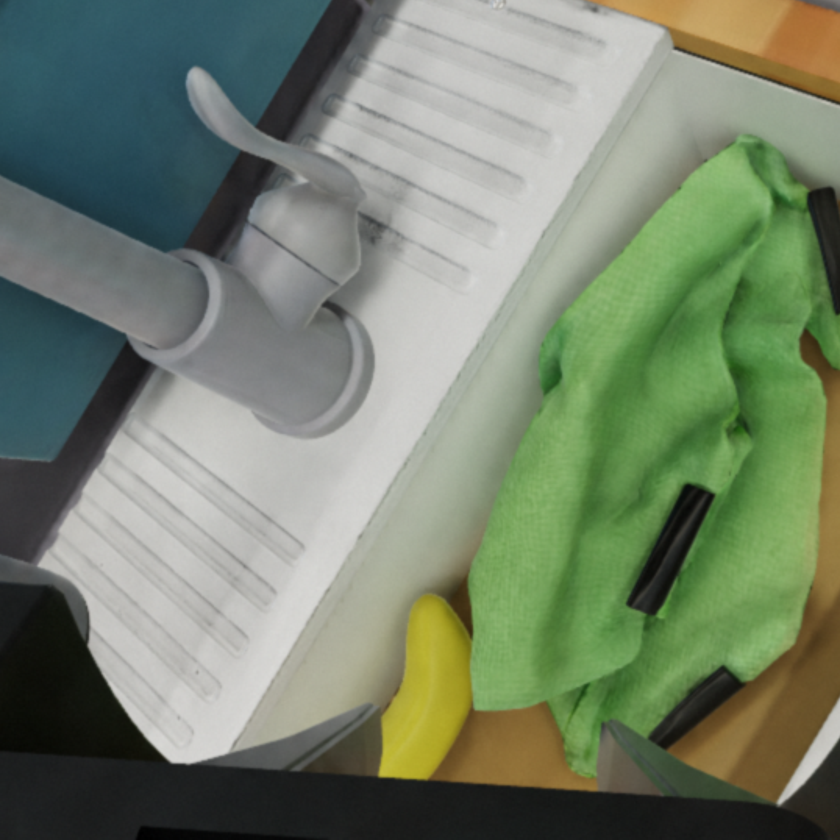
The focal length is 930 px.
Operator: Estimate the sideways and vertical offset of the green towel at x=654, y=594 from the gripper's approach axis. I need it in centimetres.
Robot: 5.1 cm to the right / 10.2 cm down
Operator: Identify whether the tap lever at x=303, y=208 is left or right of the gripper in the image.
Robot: Left
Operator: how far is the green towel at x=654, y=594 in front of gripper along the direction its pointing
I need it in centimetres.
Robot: 14.5 cm
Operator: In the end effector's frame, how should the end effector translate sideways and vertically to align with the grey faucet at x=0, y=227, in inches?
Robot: 4.4 in to the left / 2.2 in up
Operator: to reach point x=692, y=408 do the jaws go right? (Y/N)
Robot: Y
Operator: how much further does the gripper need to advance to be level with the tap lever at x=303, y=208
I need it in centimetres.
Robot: 15.7 cm
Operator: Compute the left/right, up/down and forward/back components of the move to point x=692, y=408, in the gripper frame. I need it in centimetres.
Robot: 6.6 cm to the right / 5.6 cm down / 19.8 cm forward
